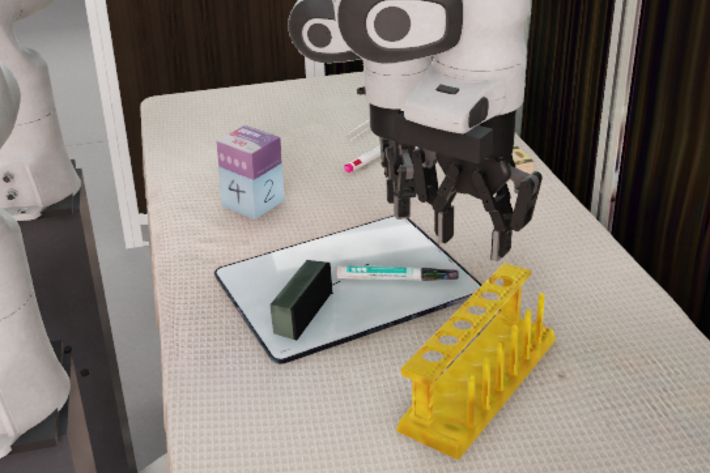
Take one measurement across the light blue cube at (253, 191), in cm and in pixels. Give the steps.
Actual span ≈ 9.6 cm
Opposite edges: (221, 194), (283, 190)
Span in pixels = √((283 − 221)² + (194 − 190)²) = 62 px
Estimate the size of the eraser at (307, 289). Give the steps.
Actual span ≈ 11.7 cm
Opposite edges: (275, 334), (328, 261)
Span in pixels = √((328 − 275)² + (334 − 261)²) = 90 px
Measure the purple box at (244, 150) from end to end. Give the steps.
Actual span ≈ 10.4 cm
Opposite edges: (215, 141), (281, 163)
Span in pixels = √((281 − 215)² + (163 − 141)²) = 70 px
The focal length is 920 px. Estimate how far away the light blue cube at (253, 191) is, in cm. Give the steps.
Distance from the camera = focal length × actual span ÷ span in pixels = 920 × 9.6 ÷ 62 = 142.5 cm
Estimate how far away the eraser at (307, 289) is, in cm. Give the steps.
Distance from the camera = focal length × actual span ÷ span in pixels = 920 × 11.7 ÷ 90 = 119.6 cm
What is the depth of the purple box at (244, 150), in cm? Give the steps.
Distance from the camera = focal length × actual span ÷ span in pixels = 920 × 10.4 ÷ 70 = 136.7 cm
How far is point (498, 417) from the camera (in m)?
0.99
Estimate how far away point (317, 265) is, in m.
1.17
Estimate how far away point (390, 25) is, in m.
0.80
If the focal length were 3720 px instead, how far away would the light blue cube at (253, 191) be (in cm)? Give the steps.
Distance from the camera = focal length × actual span ÷ span in pixels = 3720 × 9.6 ÷ 62 = 576.0 cm
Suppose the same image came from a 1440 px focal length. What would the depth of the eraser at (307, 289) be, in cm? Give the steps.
Distance from the camera = focal length × actual span ÷ span in pixels = 1440 × 11.7 ÷ 90 = 187.2 cm
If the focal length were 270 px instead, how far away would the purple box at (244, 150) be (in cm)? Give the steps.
Distance from the camera = focal length × actual span ÷ span in pixels = 270 × 10.4 ÷ 70 = 40.1 cm
